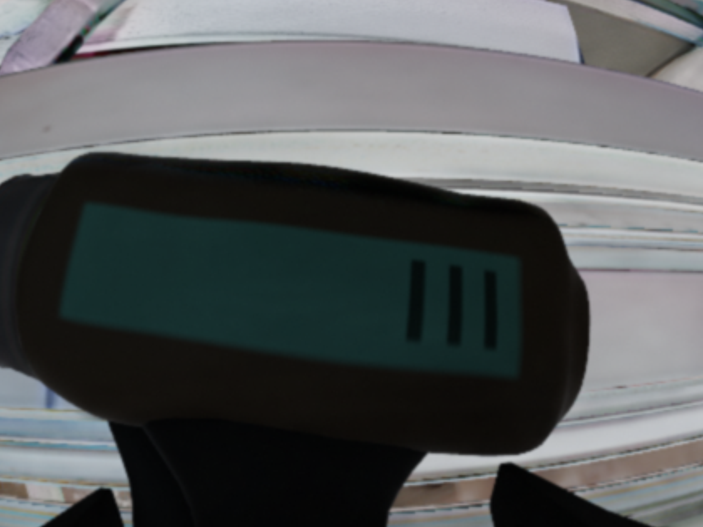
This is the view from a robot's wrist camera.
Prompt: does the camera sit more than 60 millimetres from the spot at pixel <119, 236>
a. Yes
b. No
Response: a.

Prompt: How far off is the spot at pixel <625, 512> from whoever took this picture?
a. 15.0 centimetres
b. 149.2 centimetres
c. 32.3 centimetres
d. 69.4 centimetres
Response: a.

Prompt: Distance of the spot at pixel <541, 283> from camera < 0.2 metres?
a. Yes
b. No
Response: a.

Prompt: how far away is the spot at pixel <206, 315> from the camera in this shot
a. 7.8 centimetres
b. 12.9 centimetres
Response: a.

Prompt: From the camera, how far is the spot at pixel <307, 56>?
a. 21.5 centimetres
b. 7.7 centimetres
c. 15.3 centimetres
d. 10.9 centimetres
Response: c.

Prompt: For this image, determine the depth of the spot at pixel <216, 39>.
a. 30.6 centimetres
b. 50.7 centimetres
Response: a.

